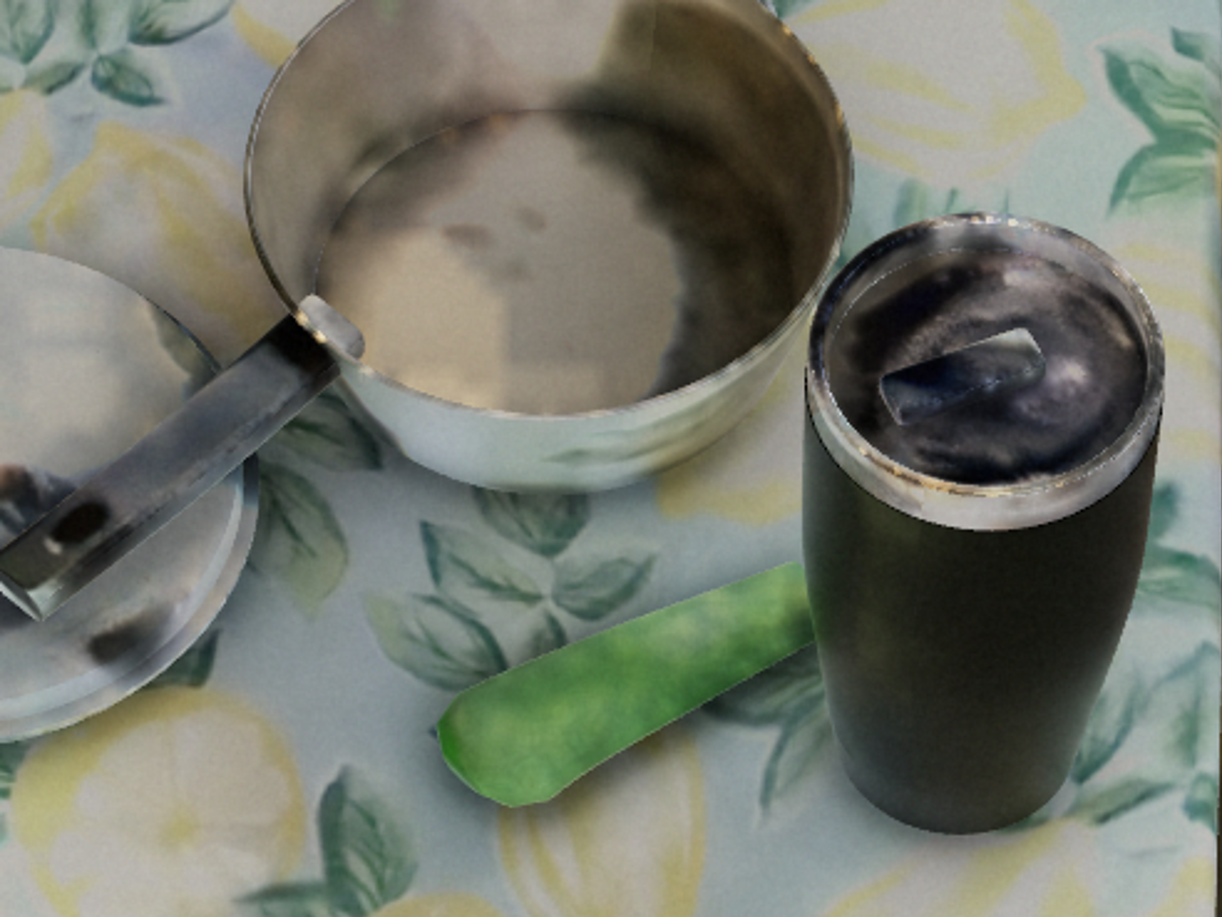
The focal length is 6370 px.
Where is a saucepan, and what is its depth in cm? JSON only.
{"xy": [438, 274], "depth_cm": 176.0}
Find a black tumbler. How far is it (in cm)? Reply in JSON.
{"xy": [954, 520], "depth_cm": 152.5}
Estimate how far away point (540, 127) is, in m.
1.787
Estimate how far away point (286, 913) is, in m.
1.652
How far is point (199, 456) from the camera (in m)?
1.663
